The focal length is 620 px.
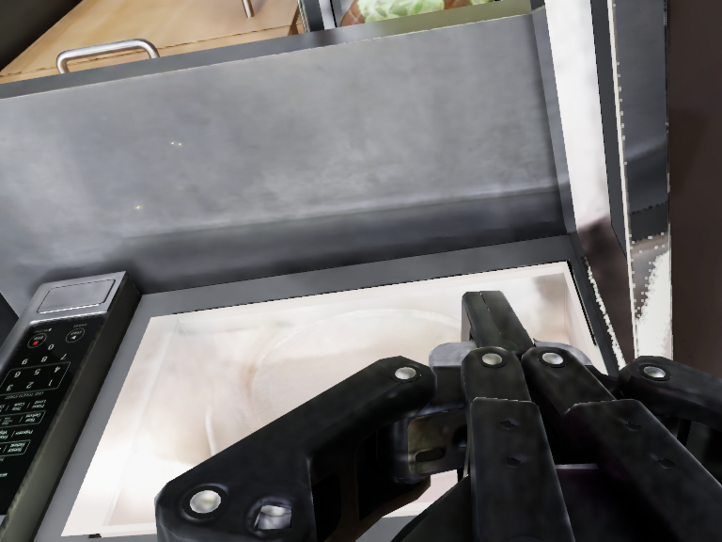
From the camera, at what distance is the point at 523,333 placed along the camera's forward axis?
0.143 metres

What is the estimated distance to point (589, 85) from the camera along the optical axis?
0.387 m

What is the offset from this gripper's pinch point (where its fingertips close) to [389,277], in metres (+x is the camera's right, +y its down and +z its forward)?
(-0.007, -0.009, 0.395)

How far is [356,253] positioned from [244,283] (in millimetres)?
114

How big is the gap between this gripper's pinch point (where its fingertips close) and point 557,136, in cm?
32.3

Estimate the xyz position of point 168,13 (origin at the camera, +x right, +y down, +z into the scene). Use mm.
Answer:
(-233, -311, 748)

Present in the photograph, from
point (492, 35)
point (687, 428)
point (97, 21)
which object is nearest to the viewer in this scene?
point (687, 428)

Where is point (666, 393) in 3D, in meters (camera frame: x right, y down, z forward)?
(0.057, 0.023, 0.115)

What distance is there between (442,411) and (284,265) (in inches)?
20.51

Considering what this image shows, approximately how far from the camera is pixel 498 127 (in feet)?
1.711

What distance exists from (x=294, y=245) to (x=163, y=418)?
20.2 centimetres

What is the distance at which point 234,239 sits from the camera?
0.611m

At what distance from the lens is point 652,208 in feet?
0.719

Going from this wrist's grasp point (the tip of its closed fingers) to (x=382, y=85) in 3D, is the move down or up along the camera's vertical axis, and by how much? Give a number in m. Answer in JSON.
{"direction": "up", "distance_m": 0.165}

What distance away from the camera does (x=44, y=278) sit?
2.149 feet

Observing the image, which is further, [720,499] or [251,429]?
[251,429]

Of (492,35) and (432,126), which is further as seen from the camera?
(432,126)

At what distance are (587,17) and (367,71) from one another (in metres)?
0.185

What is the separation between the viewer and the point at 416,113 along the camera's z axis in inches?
20.31

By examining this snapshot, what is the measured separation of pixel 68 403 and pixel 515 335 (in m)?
0.460

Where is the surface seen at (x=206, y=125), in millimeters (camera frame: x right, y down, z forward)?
(-133, -125, 531)

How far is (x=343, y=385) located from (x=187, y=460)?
0.514 metres

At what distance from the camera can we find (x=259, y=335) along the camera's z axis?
0.609 meters

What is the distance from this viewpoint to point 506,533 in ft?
0.249

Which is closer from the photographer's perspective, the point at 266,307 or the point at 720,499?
the point at 720,499

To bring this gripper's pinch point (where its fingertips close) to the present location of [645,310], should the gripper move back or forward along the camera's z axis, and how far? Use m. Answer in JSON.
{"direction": "forward", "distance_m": 0.103}

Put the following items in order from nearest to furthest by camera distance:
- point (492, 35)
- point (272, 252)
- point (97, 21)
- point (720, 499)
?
1. point (720, 499)
2. point (492, 35)
3. point (272, 252)
4. point (97, 21)
